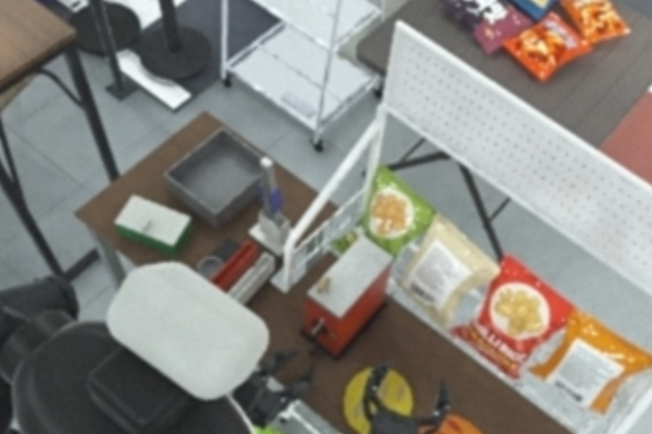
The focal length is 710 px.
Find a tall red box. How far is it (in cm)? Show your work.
Pixel: (351, 306)
Edge pixels: (313, 339), (388, 253)
Apparent span = sqrt((388 - 313)^2 + (339 - 253)^2) = 114 px
Physical span ≈ 21.6 cm
Depth = focal length * physical span / apparent span = 710 * 21.6 / 114 = 134.5 cm
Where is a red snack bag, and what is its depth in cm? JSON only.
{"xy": [514, 294], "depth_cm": 138.4}
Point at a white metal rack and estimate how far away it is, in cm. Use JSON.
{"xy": [333, 78], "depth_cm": 286.9}
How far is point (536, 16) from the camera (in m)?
2.14
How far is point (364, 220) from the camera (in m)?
1.53
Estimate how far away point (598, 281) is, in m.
2.65
